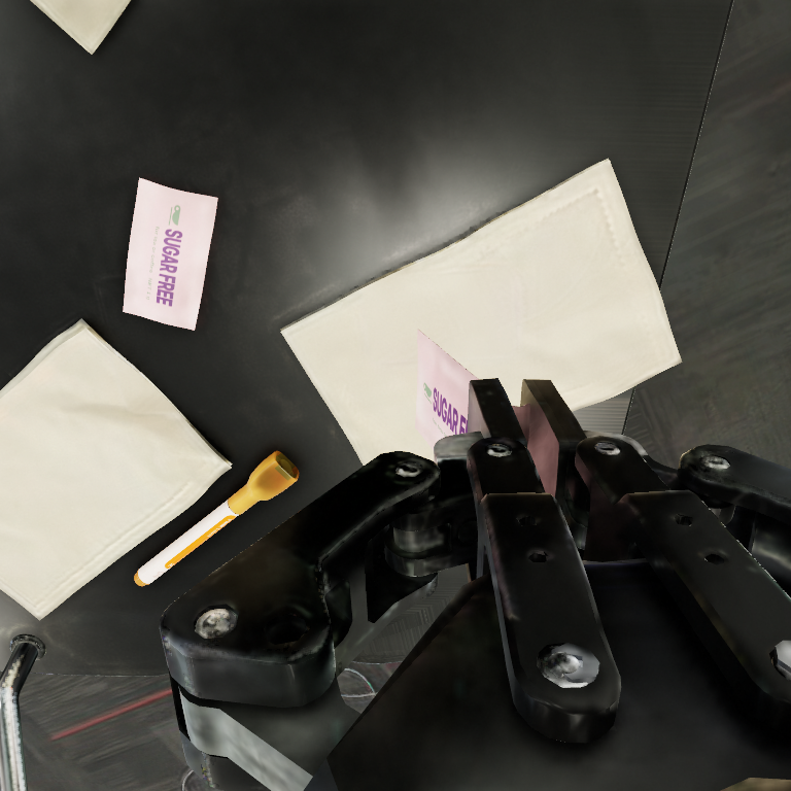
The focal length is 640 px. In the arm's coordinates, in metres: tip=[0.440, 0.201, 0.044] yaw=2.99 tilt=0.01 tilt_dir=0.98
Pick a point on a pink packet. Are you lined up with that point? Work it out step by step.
Pink packet: at (186, 235)
Spot straight below the gripper: (451, 283)
Error right in the image ≈ -0.119 m
Error up in the image ≈ 0.025 m
Image right, in the arm's axes = (cos(yaw), sin(yaw)) = (cos(2.99), sin(2.99)) = (-0.989, 0.151)
Image up, in the arm's axes = (-sin(yaw), cos(yaw)) = (-0.151, -0.989)
Move = error right × image right + error up × image up = -0.119 × (-0.989, 0.151) + 0.025 × (-0.151, -0.989) = (0.114, -0.043) m
Target = tip + move = (0.440, 0.201) + (0.114, -0.043) = (0.554, 0.158) m
Length of the move = √(0.114² + (-0.043)²) = 0.122 m
Lined up (within 0.02 m)? 0.122 ≥ 0.02, so no
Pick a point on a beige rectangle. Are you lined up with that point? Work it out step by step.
Beige rectangle: at (58, 494)
Spot straight below the gripper: (451, 283)
Error right in the image ≈ -0.210 m
Error up in the image ≈ -0.110 m
Image right, in the arm's axes = (cos(yaw), sin(yaw)) = (cos(2.99), sin(2.99)) = (-0.989, 0.151)
Image up, in the arm's axes = (-sin(yaw), cos(yaw)) = (-0.151, -0.989)
Move = error right × image right + error up × image up = -0.210 × (-0.989, 0.151) + (-0.110) × (-0.151, -0.989) = (0.224, 0.077) m
Target = tip + move = (0.440, 0.201) + (0.224, 0.077) = (0.664, 0.278) m
Length of the move = √(0.224² + 0.077²) = 0.237 m
Lined up (within 0.02 m)? 0.237 ≥ 0.02, so no
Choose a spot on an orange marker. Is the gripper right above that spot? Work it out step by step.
Orange marker: at (209, 524)
Spot straight below the gripper: (451, 283)
Error right in the image ≈ -0.127 m
Error up in the image ≈ -0.126 m
Image right, in the arm's axes = (cos(yaw), sin(yaw)) = (cos(2.99), sin(2.99)) = (-0.989, 0.151)
Image up, in the arm's axes = (-sin(yaw), cos(yaw)) = (-0.151, -0.989)
Move = error right × image right + error up × image up = -0.127 × (-0.989, 0.151) + (-0.126) × (-0.151, -0.989) = (0.145, 0.105) m
Target = tip + move = (0.440, 0.201) + (0.145, 0.105) = (0.585, 0.306) m
Length of the move = √(0.145² + 0.105²) = 0.179 m
Lined up (within 0.02 m)? 0.179 ≥ 0.02, so no
